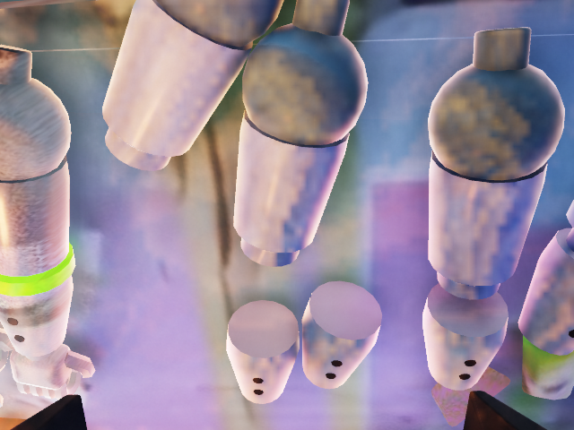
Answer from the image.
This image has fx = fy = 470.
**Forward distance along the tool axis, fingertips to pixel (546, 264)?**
61 mm

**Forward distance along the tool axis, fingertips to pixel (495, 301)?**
66 mm

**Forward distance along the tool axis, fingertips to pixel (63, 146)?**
70 mm

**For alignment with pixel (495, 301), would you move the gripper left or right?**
right

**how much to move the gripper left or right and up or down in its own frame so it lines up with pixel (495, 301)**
right: 83 mm / down: 11 mm

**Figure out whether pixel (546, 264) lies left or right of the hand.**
right

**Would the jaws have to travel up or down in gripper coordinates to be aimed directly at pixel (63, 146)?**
up

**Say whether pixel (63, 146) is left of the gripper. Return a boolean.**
true

